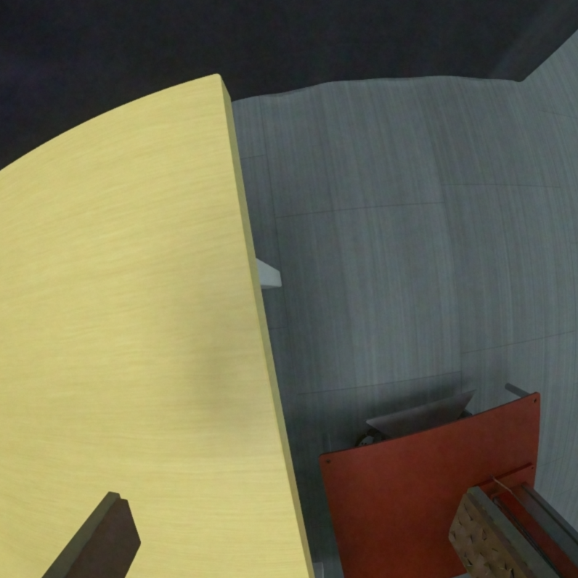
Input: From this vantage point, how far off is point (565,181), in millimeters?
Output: 840
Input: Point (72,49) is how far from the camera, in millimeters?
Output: 480
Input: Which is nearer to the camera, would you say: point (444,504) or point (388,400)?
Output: point (444,504)
